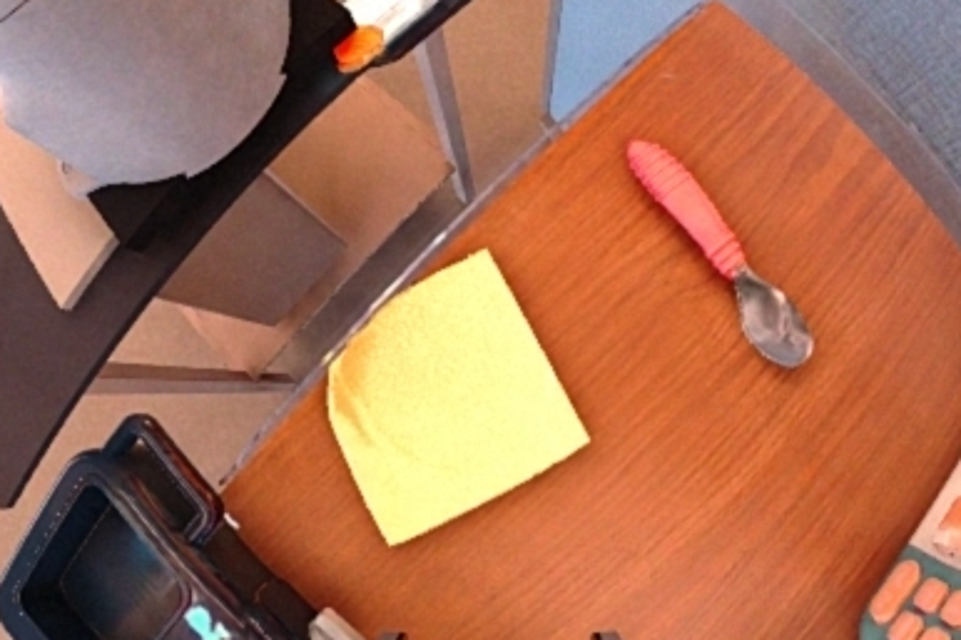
### Give me the width of the yellow folded cloth, please. Report lengths in m. A rough figure will do.
0.10 metres.

### Please report the distance between the lens and the yellow folded cloth. Report lengths in m. A rough figure will do.
0.26 metres.

